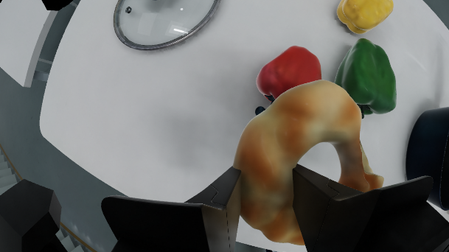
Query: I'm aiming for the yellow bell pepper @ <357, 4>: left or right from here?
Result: right
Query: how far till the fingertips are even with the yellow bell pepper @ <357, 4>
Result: about 100 millimetres
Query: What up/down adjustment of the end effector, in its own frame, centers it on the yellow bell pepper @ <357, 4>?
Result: up 159 millimetres
